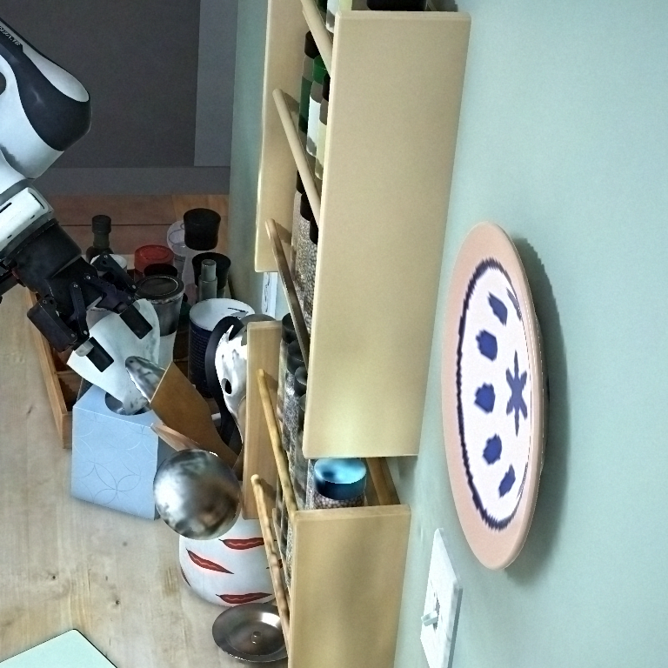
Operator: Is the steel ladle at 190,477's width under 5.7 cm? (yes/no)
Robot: No
